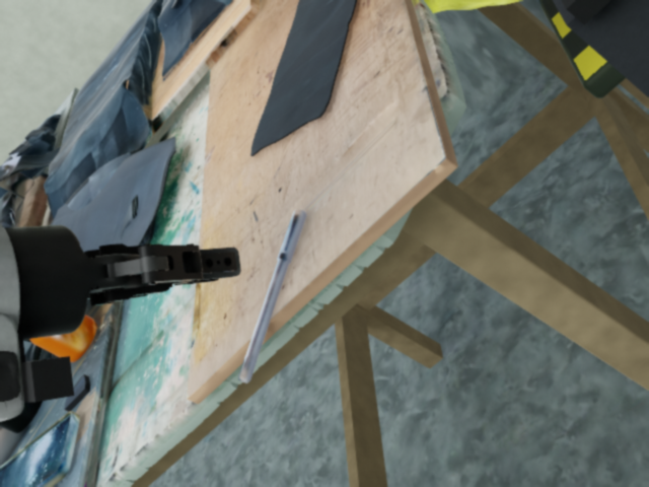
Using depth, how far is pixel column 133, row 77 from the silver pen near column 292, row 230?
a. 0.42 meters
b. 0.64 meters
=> b
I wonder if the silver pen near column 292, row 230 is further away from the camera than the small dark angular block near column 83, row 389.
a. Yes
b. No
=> b
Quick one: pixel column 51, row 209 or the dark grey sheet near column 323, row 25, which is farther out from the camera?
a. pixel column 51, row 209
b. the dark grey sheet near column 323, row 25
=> a
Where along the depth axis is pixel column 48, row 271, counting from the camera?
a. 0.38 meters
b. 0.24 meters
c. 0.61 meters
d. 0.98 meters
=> c
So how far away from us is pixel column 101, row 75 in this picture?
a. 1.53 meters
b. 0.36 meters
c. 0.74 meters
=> a
